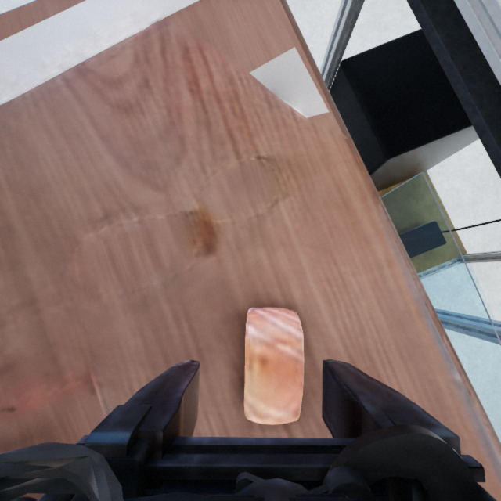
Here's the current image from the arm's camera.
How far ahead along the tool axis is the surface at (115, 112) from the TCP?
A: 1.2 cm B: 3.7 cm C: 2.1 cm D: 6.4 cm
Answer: B
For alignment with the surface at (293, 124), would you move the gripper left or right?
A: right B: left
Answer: A
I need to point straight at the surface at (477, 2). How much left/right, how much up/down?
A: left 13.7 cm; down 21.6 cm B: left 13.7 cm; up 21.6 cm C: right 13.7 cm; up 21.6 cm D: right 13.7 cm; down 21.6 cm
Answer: C
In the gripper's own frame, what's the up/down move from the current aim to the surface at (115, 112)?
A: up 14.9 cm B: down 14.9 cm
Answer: A
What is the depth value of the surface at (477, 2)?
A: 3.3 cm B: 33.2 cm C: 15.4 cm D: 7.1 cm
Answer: C
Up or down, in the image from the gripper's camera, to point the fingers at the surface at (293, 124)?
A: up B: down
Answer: A
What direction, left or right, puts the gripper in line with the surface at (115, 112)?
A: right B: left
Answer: B
